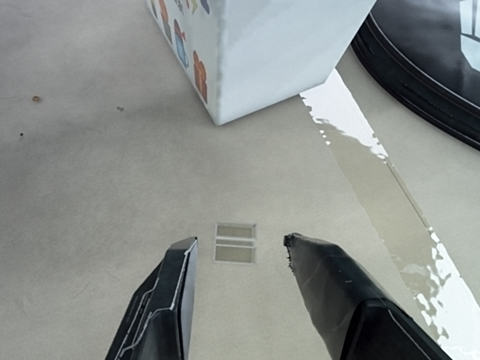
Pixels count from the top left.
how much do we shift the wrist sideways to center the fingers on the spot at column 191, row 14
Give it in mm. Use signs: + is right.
-25
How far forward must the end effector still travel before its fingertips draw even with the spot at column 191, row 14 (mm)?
79
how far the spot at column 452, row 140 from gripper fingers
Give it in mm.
235
